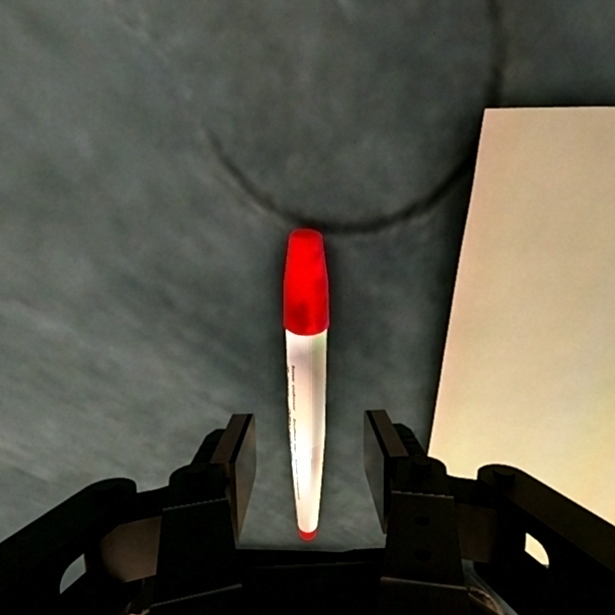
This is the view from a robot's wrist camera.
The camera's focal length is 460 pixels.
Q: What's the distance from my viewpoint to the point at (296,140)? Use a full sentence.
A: The point at (296,140) sits 5.3 in from the camera.
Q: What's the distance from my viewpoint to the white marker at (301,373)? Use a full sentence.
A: The white marker at (301,373) sits 6.2 in from the camera.
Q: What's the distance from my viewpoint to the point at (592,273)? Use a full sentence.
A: The point at (592,273) sits 5.6 in from the camera.
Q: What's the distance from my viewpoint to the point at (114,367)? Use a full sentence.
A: The point at (114,367) sits 6.8 in from the camera.
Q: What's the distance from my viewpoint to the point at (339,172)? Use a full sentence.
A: The point at (339,172) sits 5.5 in from the camera.
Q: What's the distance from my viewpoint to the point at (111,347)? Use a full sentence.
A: The point at (111,347) sits 6.6 in from the camera.
